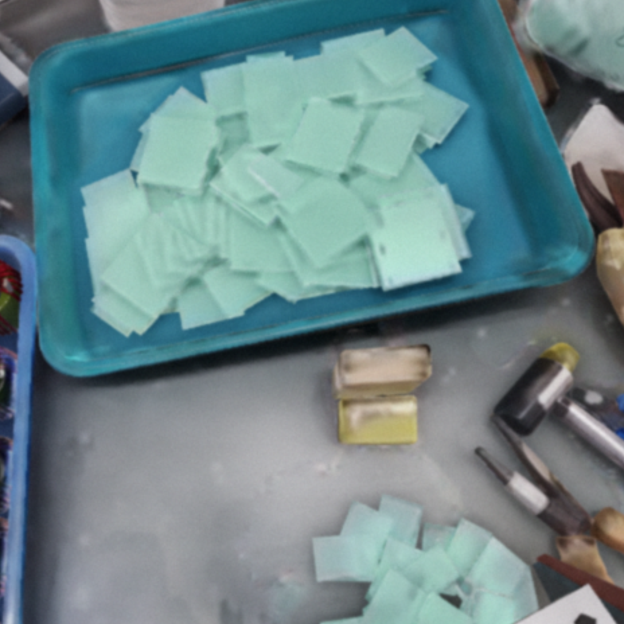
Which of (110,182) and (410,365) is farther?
(110,182)

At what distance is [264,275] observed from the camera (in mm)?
362

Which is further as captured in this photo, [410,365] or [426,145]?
[426,145]

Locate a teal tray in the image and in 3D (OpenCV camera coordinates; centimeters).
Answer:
[81,104], at (-17.7, -15.9, 41.0)

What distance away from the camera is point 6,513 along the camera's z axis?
32.4cm

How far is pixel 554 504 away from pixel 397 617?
10.7 centimetres

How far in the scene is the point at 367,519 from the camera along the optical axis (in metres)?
0.331

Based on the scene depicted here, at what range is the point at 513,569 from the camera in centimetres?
32.3

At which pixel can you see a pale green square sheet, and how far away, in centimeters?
(398, 245), 35.6 centimeters

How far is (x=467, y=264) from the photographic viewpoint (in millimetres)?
370

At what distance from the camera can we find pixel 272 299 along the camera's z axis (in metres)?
0.363

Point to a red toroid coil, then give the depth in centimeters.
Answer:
(0,280), 32.9 centimeters

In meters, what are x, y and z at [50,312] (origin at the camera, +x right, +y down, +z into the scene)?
(-0.161, 0.000, 0.330)

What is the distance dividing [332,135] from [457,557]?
270 millimetres

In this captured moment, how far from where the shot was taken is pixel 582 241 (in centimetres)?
34.2

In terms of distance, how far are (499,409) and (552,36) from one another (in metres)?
0.258

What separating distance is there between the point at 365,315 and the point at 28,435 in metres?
0.208

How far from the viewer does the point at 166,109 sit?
1.306ft

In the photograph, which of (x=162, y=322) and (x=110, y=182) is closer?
(x=162, y=322)

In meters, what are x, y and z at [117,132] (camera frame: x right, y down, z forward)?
(-0.145, -0.134, 0.402)
